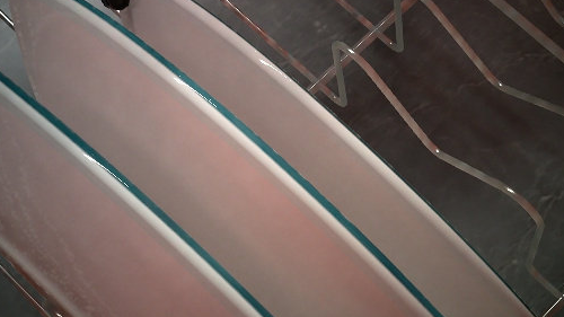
Input: How far into the scene is the wire dish rack near 373,33, counting from the camera?
Options: 518 mm | 3553 mm | 984 mm | 1870 mm
Output: 518 mm
Input: How far into the scene is the spot at 468,86, counting from the camera?
Options: 546 mm | 204 mm | 334 mm
Output: 546 mm
Input: How far off is the spot at 560,194 from whoever took this picture?
Options: 825 mm | 531 mm
Output: 531 mm
